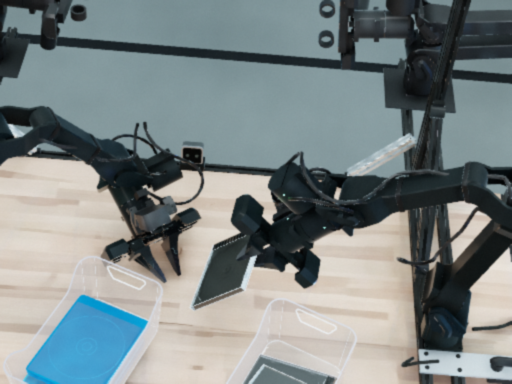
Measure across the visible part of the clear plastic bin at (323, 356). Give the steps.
Physical size ≈ 15.7 cm
Opposite edges: (253, 339), (341, 379)
Size in pixels = √((341 − 253)² + (379 − 339)²) = 97 px
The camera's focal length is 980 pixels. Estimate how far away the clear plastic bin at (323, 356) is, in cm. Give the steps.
Distance = focal length × physical size ÷ size in pixels = 980 × 15.7 ÷ 97 = 158.6 cm
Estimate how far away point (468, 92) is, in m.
3.284
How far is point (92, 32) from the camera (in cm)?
338.1
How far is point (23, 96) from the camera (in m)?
3.145
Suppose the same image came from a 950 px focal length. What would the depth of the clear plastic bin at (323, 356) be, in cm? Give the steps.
Distance = focal length × physical size ÷ size in pixels = 950 × 15.7 ÷ 97 = 153.8 cm
